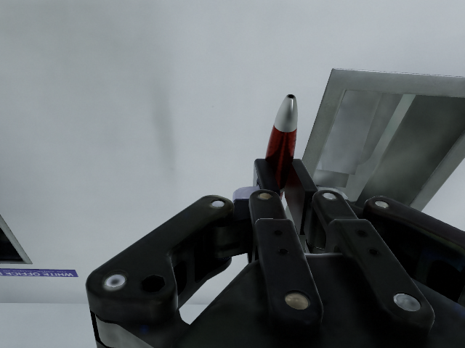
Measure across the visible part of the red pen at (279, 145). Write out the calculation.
Physical span ≈ 1.2 cm
Endpoints: (268, 143), (294, 148)
Span in the image = √((294 - 268)² + (148 - 143)²) = 26 px
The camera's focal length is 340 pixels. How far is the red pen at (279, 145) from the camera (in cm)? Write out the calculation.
Depth = focal length · physical span / span in the image = 340 · 1.2 / 26 = 15.7 cm
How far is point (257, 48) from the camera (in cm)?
25.5
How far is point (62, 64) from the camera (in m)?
0.261
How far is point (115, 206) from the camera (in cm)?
39.0
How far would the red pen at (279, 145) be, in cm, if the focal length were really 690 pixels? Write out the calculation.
Depth = focal length · physical span / span in the image = 690 · 1.2 / 26 = 31.8 cm
